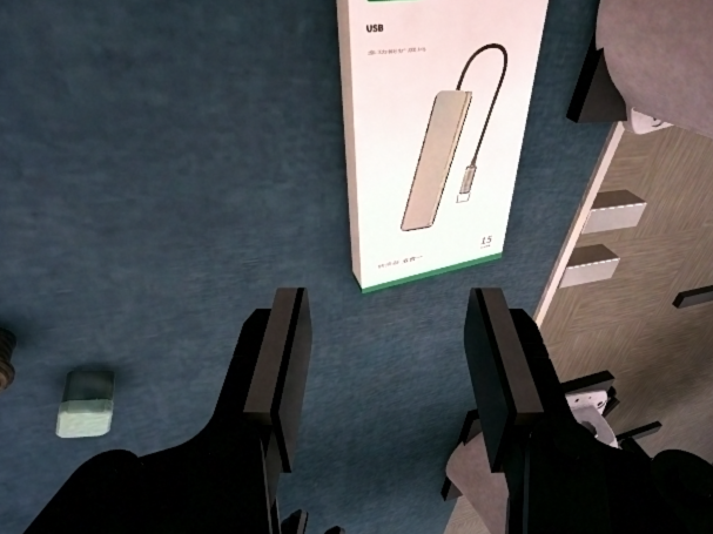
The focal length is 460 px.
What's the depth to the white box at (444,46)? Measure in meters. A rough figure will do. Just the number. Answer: 0.23
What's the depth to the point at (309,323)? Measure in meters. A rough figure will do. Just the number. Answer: 0.12
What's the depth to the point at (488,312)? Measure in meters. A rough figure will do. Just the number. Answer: 0.11
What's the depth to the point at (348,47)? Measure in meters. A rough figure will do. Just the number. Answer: 0.22
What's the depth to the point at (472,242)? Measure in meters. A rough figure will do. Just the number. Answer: 0.33
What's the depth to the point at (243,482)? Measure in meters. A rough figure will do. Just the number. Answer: 0.08
